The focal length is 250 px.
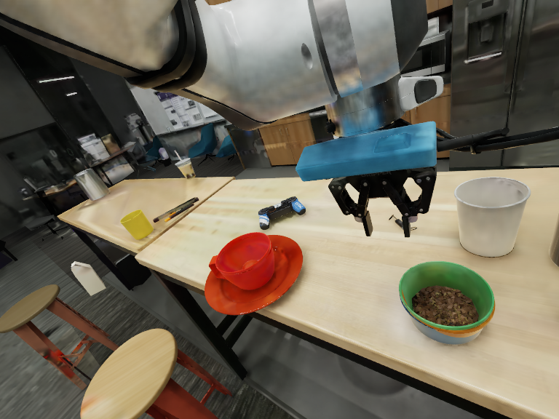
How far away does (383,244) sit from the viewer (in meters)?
0.577

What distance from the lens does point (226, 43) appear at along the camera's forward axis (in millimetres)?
176

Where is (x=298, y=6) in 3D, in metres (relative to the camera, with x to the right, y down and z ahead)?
(0.012, -0.133, 0.163)

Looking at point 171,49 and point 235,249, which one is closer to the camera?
point 171,49

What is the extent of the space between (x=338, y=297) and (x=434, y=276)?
0.175 m

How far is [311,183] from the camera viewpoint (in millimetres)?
966

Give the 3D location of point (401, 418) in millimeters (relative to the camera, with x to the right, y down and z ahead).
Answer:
(518, 890, 1062)

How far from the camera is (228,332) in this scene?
1.703 m

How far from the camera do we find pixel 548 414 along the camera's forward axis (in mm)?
281

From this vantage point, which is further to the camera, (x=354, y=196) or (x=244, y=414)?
(x=244, y=414)

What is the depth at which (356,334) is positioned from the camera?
42.7 centimetres

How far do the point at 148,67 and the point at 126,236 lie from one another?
1.235 meters

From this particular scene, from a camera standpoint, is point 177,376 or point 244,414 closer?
point 244,414

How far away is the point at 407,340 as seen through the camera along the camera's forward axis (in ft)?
1.288

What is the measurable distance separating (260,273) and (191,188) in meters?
1.032

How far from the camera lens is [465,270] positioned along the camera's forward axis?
39.2 centimetres

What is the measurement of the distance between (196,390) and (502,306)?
1.605 meters
